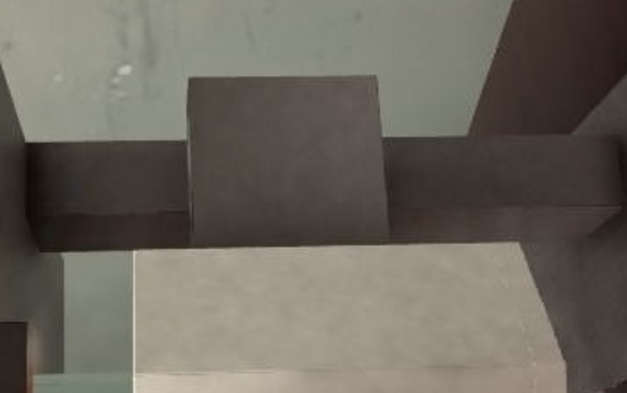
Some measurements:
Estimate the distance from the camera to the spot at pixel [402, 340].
About 20.8 centimetres.

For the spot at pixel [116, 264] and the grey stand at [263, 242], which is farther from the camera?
The spot at pixel [116, 264].

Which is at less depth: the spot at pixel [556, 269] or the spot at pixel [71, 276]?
The spot at pixel [556, 269].

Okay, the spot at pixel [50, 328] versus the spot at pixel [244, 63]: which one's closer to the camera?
The spot at pixel [50, 328].

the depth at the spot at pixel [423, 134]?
About 97.7 centimetres.

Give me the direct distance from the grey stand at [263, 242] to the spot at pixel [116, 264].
About 84.3 centimetres.

